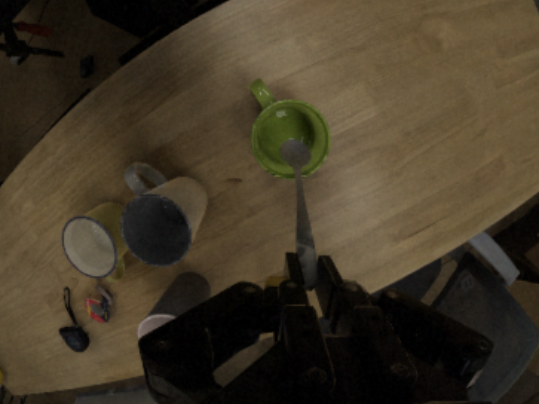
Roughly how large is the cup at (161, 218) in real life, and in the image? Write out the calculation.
Real span ≈ 8.3 cm
Endpoints: (124, 207), (197, 230)
Apparent span = √((197 - 124)² + (230 - 207)²) = 77 px
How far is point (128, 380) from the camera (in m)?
1.551
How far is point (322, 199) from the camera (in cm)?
40.7
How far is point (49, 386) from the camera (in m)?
0.636
